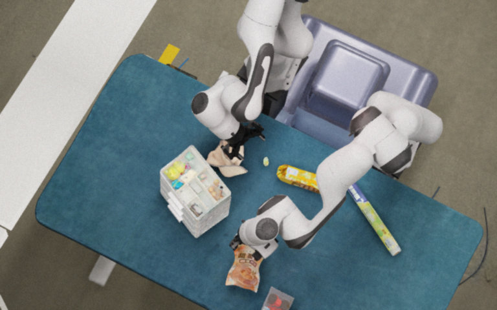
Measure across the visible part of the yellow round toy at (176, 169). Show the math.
Real size ≈ 6.7 cm
Edges: (167, 177), (183, 164)
Apparent size = √((183 - 167)² + (177 - 164)²) = 21 px
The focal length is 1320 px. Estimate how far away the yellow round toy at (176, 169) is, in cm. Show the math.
Distance from the camera = focal length × real size / apparent size = 1320 × 6.7 / 21 = 421.1 cm
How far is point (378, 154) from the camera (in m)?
3.902
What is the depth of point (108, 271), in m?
5.077
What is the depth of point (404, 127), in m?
3.946
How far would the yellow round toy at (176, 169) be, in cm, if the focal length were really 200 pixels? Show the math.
Distance from the camera = focal length × real size / apparent size = 200 × 6.7 / 21 = 63.8 cm
